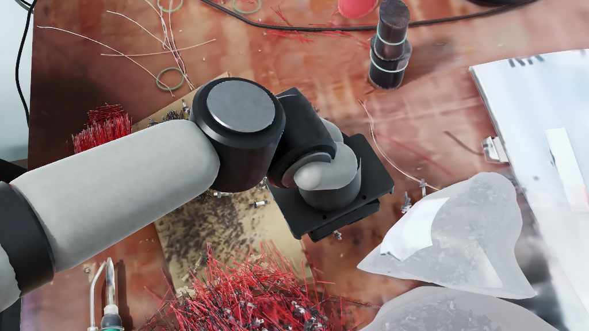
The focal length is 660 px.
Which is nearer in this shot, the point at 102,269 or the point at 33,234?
the point at 33,234

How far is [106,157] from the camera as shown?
0.387 m

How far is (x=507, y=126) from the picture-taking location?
720mm

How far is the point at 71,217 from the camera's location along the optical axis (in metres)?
0.360

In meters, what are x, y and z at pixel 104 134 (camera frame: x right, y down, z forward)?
(-0.219, -0.036, 0.760)

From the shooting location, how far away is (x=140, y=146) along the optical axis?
15.70 inches

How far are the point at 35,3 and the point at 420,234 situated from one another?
0.573 metres

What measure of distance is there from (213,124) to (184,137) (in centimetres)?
2.2

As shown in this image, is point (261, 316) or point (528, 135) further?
point (528, 135)

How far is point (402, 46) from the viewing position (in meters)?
0.698

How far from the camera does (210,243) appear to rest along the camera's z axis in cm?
68.3

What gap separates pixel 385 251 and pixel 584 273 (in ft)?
0.635

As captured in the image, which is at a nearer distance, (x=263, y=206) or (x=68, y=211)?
(x=68, y=211)

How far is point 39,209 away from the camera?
13.95 inches

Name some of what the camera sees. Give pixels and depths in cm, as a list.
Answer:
- white flat strip (570, 169): 68.2 cm
- green soldering gun (115, 319): 63.6 cm
- black power cord (362, 27): 80.2 cm

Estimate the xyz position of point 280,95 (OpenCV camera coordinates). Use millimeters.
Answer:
(-13, -68, 638)

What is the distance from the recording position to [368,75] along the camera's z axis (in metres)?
0.769

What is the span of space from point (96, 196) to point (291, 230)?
0.239 meters
